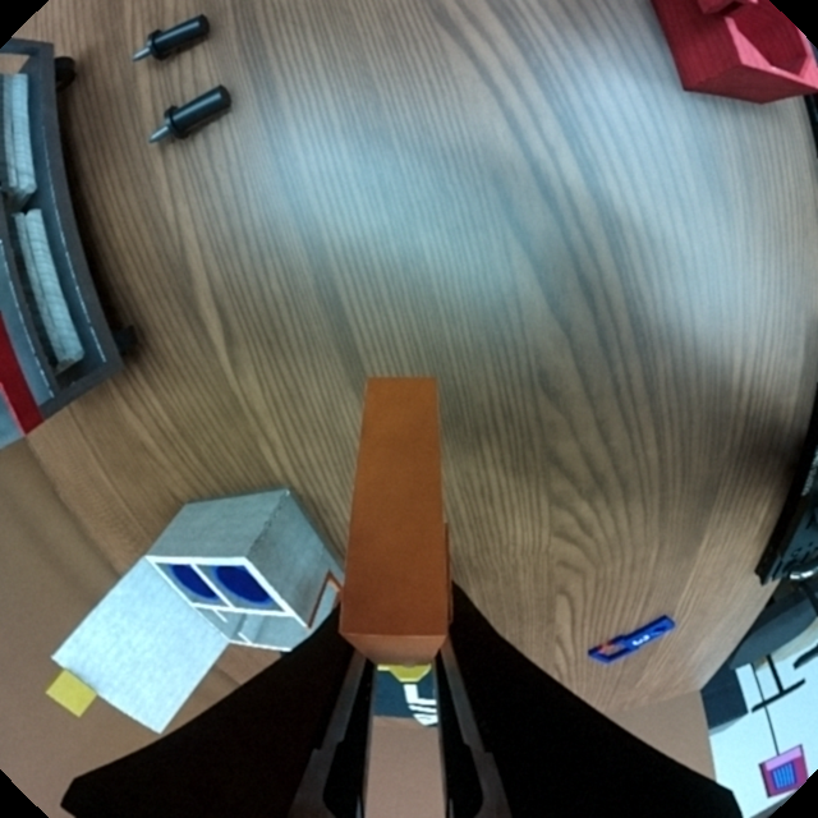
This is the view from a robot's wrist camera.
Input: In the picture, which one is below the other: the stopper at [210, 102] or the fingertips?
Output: the fingertips
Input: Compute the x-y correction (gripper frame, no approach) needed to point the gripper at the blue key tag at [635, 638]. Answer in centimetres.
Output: 21.6cm right, 21.8cm down
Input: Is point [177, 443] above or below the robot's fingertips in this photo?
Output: above
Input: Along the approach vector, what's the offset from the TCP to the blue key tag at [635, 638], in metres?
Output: 0.120m
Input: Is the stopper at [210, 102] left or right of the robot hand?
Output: left
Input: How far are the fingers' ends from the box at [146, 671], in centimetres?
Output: 25.2cm
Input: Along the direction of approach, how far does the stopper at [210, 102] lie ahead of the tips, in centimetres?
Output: 8.1cm
